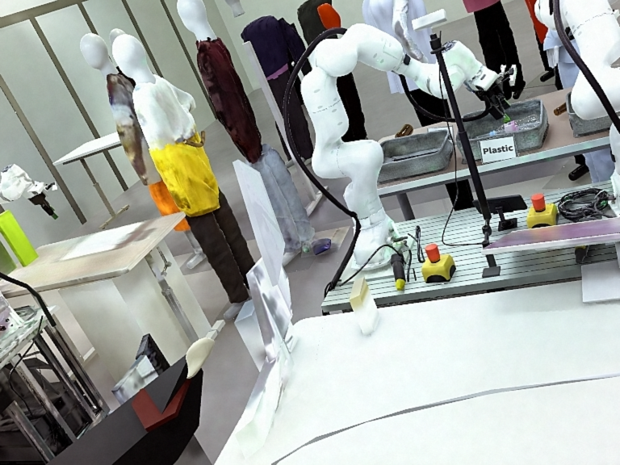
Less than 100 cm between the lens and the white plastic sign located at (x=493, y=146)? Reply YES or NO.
NO
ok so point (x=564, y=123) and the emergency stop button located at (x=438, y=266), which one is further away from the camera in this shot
Point (x=564, y=123) is the more distant one.
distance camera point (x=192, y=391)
The camera is 206 cm from point (x=192, y=391).
